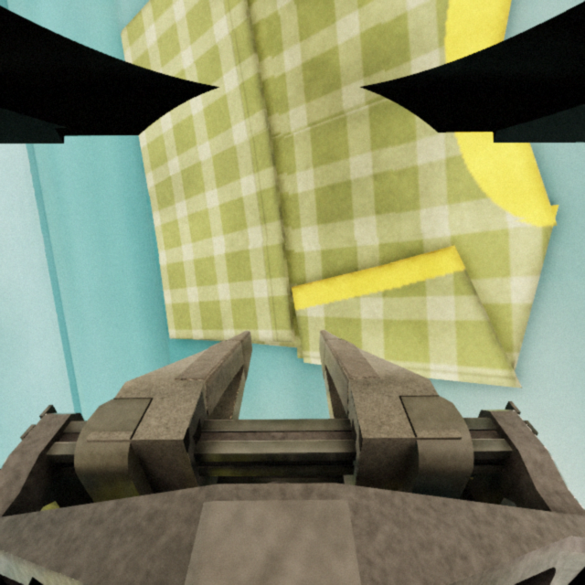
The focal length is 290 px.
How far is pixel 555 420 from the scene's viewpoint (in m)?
0.153

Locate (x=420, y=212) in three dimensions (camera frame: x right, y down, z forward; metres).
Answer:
(0.075, -0.047, 0.170)

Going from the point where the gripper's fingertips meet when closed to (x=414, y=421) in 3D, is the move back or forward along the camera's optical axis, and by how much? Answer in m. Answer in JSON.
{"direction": "back", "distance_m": 0.091}

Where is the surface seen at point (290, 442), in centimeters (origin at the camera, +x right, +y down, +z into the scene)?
(-0.1, 4.3, 8.3)

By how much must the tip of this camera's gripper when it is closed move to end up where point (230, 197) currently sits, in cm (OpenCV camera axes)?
(-4.6, -10.0, 6.8)

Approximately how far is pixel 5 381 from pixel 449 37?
22.26 inches

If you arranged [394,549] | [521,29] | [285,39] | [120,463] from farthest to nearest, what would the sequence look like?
[285,39], [521,29], [120,463], [394,549]

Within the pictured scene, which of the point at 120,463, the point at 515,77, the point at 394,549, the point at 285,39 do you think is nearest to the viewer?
the point at 515,77

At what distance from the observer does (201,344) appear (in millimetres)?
288

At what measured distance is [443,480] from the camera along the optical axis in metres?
0.075

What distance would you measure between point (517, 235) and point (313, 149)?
0.133 metres

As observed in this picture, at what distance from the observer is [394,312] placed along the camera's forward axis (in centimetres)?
18.0

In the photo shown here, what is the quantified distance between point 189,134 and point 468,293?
0.249 m

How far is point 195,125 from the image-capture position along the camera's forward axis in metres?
0.248

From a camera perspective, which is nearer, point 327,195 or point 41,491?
point 41,491

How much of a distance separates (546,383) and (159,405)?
18.6 centimetres

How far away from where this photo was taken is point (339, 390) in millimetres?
106

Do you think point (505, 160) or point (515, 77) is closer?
point (515, 77)

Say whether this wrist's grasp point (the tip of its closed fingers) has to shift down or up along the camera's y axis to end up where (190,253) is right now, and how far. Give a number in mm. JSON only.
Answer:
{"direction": "up", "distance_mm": 59}

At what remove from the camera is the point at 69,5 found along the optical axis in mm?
343

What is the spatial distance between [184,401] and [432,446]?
6.8 centimetres

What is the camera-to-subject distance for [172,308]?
29.0 cm

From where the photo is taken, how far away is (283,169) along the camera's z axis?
21.4 cm

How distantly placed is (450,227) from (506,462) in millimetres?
120

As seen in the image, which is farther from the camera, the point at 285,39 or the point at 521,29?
the point at 285,39

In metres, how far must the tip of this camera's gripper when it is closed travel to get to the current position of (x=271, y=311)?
0.061

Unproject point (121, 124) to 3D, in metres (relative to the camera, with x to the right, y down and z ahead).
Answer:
(-0.008, -0.008, 0.014)
